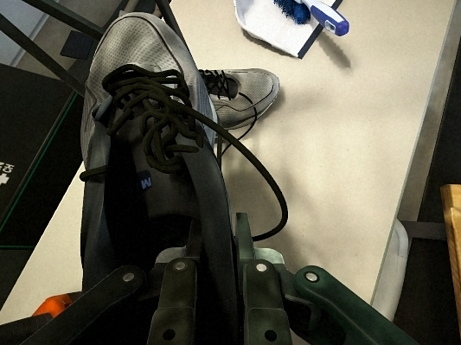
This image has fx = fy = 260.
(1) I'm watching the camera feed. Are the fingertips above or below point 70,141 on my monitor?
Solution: below
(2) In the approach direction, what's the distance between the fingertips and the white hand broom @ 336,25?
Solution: roughly 35.0 centimeters
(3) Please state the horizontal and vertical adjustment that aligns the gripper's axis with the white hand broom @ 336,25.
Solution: right 18.2 centimeters and up 12.8 centimeters
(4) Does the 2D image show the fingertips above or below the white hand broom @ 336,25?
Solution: below
